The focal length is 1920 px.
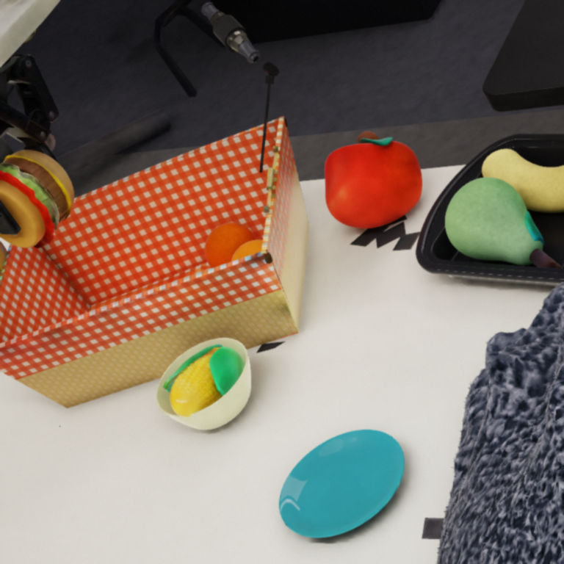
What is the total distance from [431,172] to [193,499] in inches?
14.19

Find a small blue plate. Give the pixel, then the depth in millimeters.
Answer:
[320, 479], 1384 millimeters

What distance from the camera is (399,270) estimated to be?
1533 millimetres

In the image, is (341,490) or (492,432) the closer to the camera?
(492,432)

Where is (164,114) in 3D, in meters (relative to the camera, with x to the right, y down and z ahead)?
(-0.216, -0.308, 3.540)

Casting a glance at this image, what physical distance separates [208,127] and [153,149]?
0.12m

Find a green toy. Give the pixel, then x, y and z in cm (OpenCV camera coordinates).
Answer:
(482, 202), at (15.0, -6.0, 143.9)

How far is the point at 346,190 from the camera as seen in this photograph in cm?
154.6

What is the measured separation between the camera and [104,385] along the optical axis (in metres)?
1.59

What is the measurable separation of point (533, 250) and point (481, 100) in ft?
5.68

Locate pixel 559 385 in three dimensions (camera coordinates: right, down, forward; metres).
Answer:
(0.160, 0.060, 1.103)

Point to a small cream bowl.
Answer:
(231,405)

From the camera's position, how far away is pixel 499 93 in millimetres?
1610

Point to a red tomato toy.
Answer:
[376, 168]

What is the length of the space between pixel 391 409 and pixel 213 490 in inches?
5.86

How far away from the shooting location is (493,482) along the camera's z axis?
3.790 ft

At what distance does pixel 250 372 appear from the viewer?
152.8 cm

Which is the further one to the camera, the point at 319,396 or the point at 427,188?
the point at 427,188

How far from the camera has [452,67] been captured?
127.89 inches

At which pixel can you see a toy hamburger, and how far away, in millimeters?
(29, 183), 1519 millimeters

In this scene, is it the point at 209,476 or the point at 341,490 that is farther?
the point at 209,476

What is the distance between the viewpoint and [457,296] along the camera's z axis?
4.832 ft
